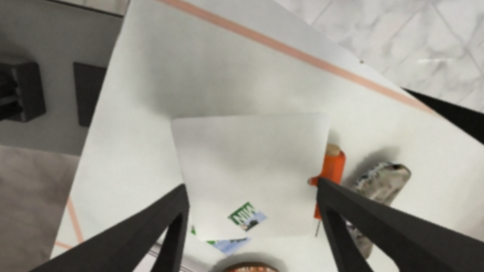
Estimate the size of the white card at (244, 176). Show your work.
Real span ~ 7.1 cm
Opposite edges: (183, 180), (320, 173)
Span in pixels = sqrt((320 - 183)**2 + (180 - 173)**2) = 137 px
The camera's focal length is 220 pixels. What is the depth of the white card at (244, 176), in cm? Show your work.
Distance = focal length * real span / span in pixels = 220 * 7.1 / 137 = 11.4 cm
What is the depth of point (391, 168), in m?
0.157
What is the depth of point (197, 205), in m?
0.123
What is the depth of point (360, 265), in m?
0.093
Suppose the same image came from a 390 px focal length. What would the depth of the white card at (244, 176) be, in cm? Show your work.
Distance = focal length * real span / span in pixels = 390 * 7.1 / 137 = 20.2 cm
